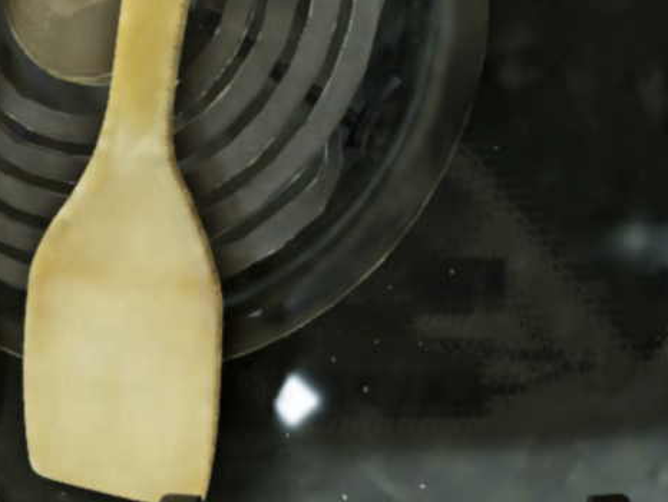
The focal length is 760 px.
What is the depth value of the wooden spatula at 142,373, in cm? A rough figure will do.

22 centimetres.

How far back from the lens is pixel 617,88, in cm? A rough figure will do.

22 centimetres.

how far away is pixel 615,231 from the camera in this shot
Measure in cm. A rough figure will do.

22 centimetres.

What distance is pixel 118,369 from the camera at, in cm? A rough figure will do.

22 centimetres.

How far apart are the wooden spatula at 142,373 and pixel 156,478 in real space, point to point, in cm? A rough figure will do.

3 centimetres.

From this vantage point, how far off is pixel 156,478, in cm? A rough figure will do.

22 centimetres.

